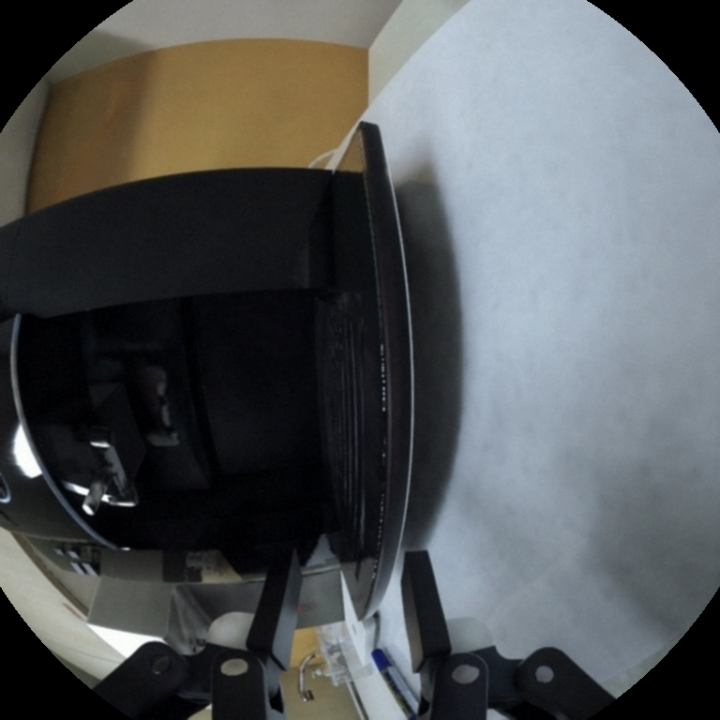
The estimated distance from the blue whiteboard marker located at (399,685) to the slatted grate located at (323,325) is 37.5 cm.
From the lens, the slatted grate located at (323,325) is about 16.2 cm away.
The 3D distance between point (127,280) and point (350,264) comes to 10.0 cm.
The distance from the camera to the blue whiteboard marker located at (399,685) comes out to 17.1 cm.
